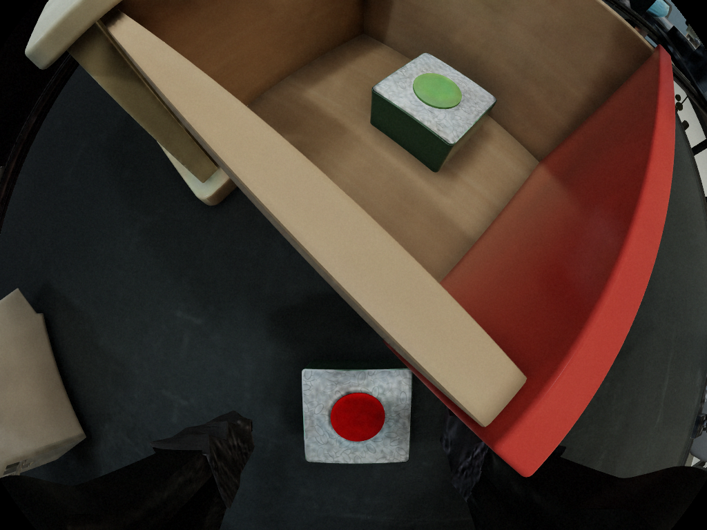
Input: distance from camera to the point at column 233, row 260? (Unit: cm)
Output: 12.0
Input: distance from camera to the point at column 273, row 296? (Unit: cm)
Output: 11.7
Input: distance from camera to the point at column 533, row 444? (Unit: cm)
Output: 1.5
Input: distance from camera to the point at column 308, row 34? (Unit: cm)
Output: 10.3
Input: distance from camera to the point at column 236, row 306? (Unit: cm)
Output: 11.6
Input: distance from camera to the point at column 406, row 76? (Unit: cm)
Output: 9.2
